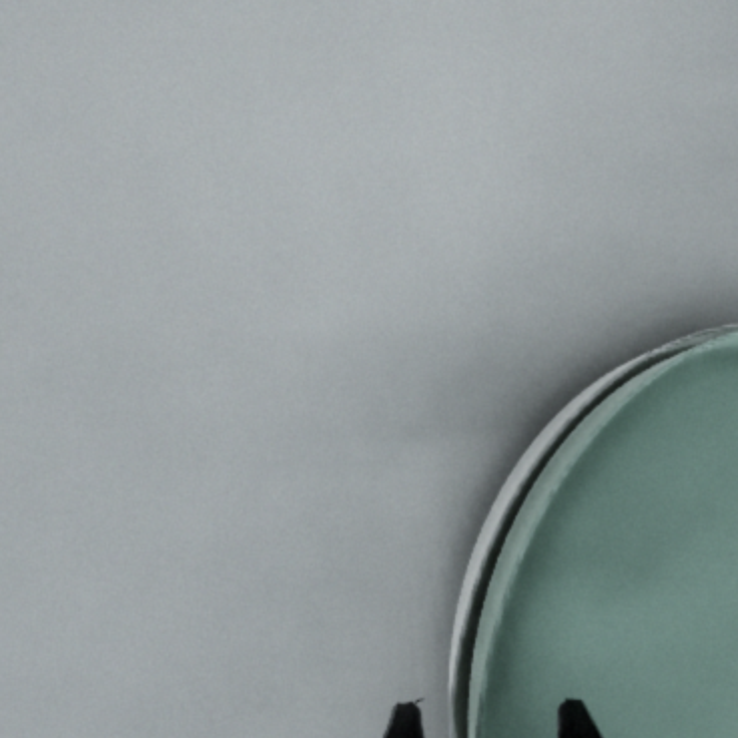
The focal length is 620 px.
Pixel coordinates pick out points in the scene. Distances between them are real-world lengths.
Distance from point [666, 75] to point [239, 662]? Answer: 199 millimeters
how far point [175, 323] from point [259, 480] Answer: 43 millimeters
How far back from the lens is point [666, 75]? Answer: 172 millimeters
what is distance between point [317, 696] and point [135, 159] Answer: 137 millimeters
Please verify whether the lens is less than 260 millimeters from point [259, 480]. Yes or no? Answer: yes
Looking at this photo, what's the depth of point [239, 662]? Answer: 167 millimeters
